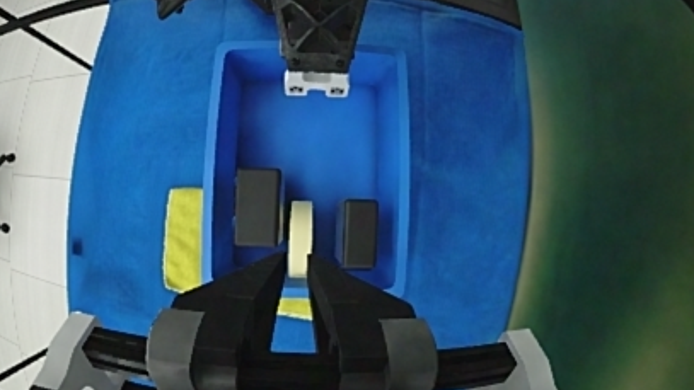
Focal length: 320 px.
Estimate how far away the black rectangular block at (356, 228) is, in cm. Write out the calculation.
True size ≈ 5.9 cm
Edge pixels: (355, 269), (358, 199)
Size in the image = √((358 - 355)² + (269 - 199)²) = 70 px
Depth = focal length × true size / size in the image = 320 × 5.9 / 70 = 27.0 cm
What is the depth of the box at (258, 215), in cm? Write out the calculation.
True size ≈ 6.9 cm
Edge pixels: (257, 246), (261, 167)
Size in the image = √((261 - 257)² + (246 - 167)²) = 79 px
Depth = focal length × true size / size in the image = 320 × 6.9 / 79 = 27.9 cm
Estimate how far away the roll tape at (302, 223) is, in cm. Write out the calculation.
True size ≈ 6.7 cm
Edge pixels: (300, 201), (300, 277)
Size in the image = 277 - 201 = 76 px
Depth = focal length × true size / size in the image = 320 × 6.7 / 76 = 28.2 cm
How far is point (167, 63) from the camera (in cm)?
40.4
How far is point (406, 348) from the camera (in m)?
0.07
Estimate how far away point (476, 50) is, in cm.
40.4
